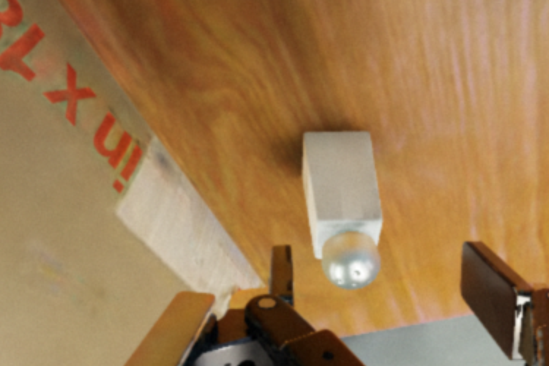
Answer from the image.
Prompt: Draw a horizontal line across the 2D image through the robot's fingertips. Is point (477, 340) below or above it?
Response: below

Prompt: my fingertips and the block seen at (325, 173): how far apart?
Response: 56mm

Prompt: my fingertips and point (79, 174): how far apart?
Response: 146mm

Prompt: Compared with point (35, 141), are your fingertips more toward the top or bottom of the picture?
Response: bottom

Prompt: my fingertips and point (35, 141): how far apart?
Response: 155mm

